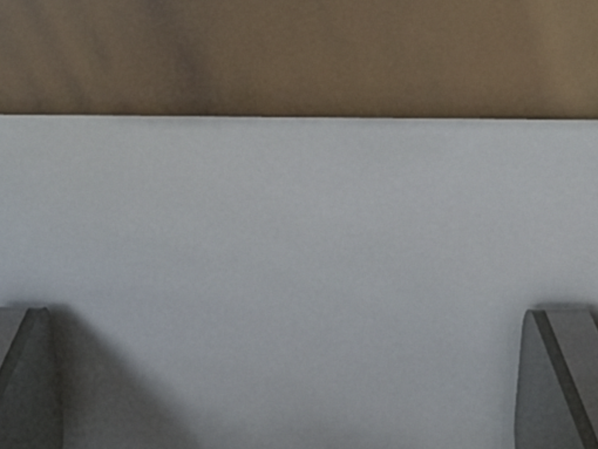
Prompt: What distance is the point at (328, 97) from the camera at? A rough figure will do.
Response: ~14 cm

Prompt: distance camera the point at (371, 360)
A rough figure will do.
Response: ~15 cm

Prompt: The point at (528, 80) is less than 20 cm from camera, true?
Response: Yes

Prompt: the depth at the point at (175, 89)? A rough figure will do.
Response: ~14 cm

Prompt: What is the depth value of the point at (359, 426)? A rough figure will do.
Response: ~16 cm

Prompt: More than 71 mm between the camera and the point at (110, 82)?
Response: Yes

